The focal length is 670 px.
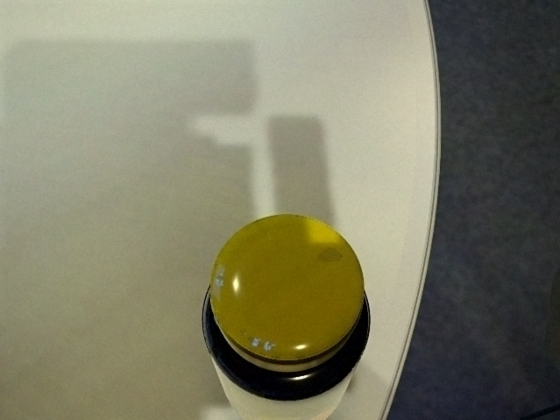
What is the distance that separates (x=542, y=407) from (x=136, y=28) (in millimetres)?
1216

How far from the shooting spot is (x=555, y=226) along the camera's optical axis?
57.19 inches

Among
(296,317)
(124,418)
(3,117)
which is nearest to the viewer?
(296,317)

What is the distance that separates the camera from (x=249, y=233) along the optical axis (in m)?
0.178

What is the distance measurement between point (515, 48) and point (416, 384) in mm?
867

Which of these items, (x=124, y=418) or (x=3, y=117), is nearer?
(x=124, y=418)

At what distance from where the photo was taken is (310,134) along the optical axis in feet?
1.044

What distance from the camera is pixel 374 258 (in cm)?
29.1

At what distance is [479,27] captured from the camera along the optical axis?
1669 mm

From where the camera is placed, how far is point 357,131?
0.319 meters

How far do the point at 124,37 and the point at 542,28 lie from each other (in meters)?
1.558

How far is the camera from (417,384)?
51.80 inches

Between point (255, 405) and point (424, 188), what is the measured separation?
14.3 cm

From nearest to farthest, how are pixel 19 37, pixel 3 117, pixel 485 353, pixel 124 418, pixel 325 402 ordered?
pixel 325 402 < pixel 124 418 < pixel 3 117 < pixel 19 37 < pixel 485 353

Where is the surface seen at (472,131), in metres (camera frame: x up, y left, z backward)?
(0.181, -0.447, -1.547)

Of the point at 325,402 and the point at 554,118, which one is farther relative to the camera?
the point at 554,118

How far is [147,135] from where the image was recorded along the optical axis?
1.043 ft

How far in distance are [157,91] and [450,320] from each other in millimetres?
1153

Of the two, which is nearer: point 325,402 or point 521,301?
point 325,402

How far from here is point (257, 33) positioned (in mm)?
345

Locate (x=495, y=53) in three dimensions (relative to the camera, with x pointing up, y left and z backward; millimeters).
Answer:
(385, -529, -1637)

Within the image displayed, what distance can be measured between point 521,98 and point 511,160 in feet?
0.562

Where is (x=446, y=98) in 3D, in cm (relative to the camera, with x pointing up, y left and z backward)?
(26.4, -39.5, -158.4)
